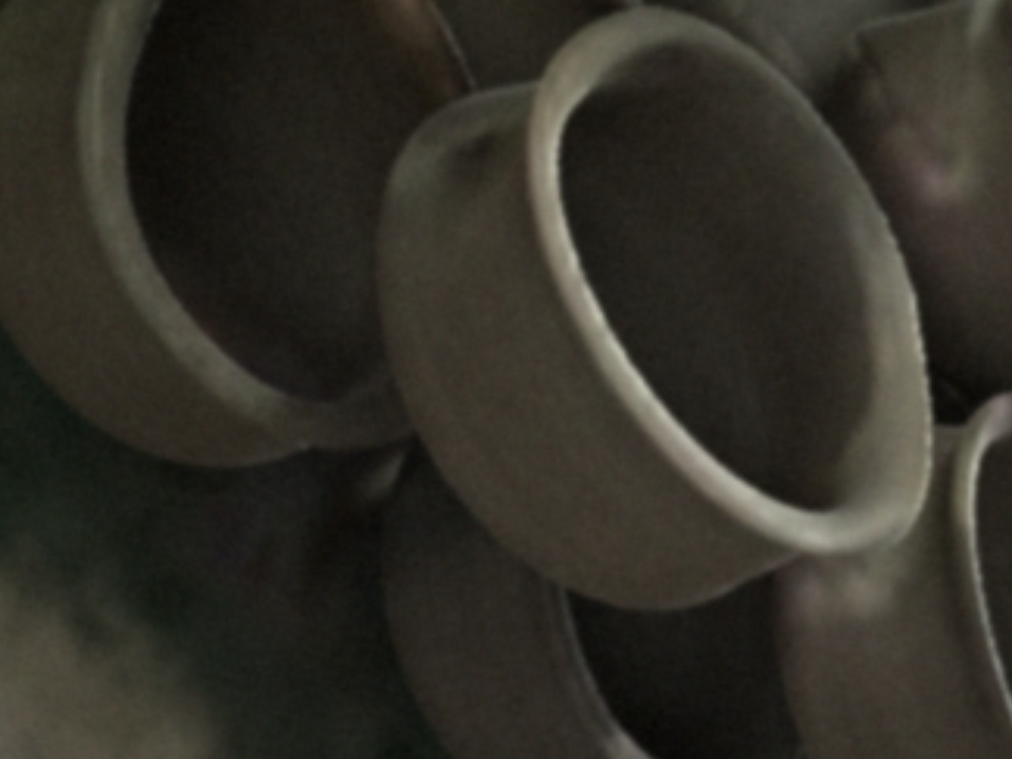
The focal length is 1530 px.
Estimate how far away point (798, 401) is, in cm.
55.6
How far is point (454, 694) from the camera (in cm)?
55.0
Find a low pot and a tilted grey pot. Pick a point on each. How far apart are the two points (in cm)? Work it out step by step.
Low pot: at (107, 210), depth ~ 42.3 cm
Tilted grey pot: at (635, 354), depth ~ 56.8 cm
Gap in the image plane ~ 15.4 cm
Depth gap = 56.8 - 42.3 = 14.5 cm
Distance = sqrt(gap in the image plane**2 + depth gap**2) = sqrt(15.4**2 + 14.5**2) = 21.2 cm
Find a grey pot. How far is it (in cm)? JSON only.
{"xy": [916, 685], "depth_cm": 52.5}
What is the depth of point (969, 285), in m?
0.589
